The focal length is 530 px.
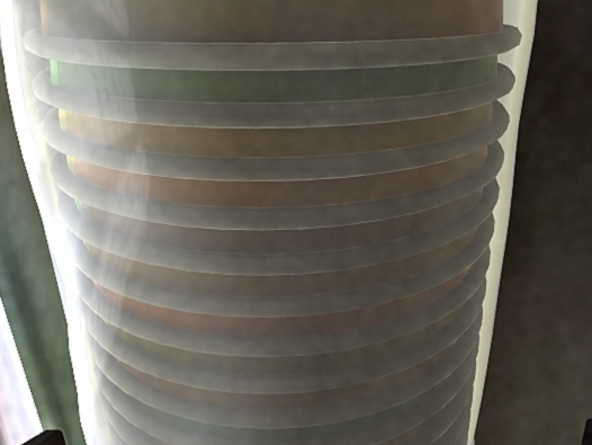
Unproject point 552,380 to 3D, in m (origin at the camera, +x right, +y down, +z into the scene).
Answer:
(0.067, 0.041, 0.137)

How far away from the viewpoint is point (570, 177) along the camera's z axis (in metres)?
0.119

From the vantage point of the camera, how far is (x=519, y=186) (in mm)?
127

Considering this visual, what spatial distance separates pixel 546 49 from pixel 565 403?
8.9cm

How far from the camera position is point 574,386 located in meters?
0.134

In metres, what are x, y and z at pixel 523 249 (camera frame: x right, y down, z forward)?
(0.057, 0.007, 0.131)

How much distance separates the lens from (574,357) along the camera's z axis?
0.431 feet

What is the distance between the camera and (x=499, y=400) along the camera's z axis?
15.0 centimetres

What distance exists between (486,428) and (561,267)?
0.192ft

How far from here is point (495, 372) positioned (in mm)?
148

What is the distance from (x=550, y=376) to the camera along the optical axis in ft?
0.450

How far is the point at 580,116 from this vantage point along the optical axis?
114 mm

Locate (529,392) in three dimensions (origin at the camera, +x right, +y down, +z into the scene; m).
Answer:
(0.064, 0.046, 0.143)

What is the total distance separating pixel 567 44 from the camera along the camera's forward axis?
0.111 metres
